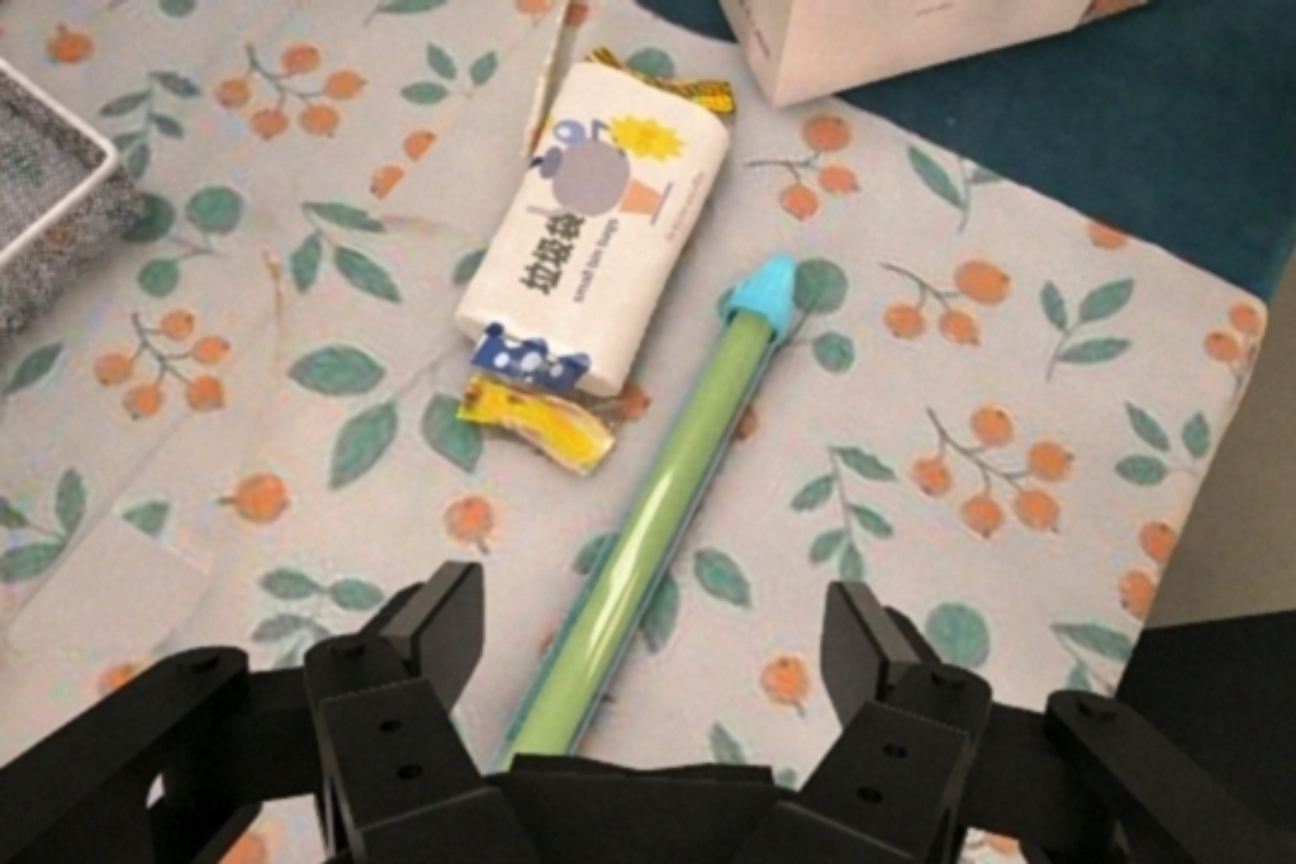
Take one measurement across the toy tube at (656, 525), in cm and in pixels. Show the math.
Physical size ≈ 2.8 cm
Edges: (623, 508), (680, 537)
Size in pixels = sqrt((680 - 623)^2 + (537 - 508)^2) = 64 px
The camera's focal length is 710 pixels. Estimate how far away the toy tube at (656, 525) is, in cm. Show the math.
Depth = focal length * physical size / size in pixels = 710 * 2.8 / 64 = 31.1 cm
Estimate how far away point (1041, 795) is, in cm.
9.8
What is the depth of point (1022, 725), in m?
0.10
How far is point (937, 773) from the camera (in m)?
0.07
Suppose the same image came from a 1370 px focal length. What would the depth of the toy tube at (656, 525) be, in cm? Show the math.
Depth = focal length * physical size / size in pixels = 1370 * 2.8 / 64 = 59.9 cm
